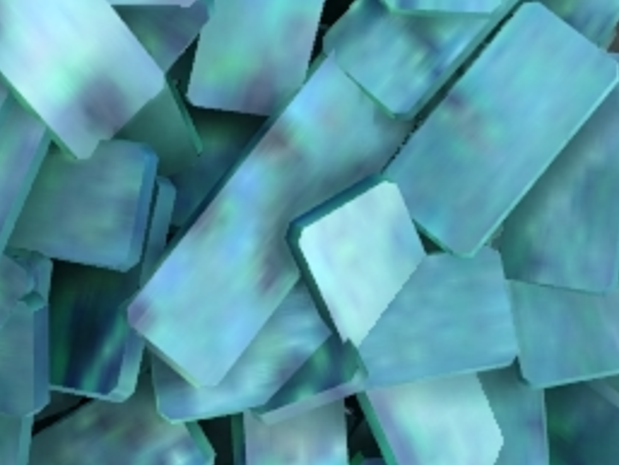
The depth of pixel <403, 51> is 137 mm.
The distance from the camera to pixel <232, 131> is 141 mm.
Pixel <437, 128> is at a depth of 137 mm.
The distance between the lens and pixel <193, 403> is 137 mm.
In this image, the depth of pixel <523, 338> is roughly 143 mm.
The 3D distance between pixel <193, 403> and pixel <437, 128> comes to 35 mm.
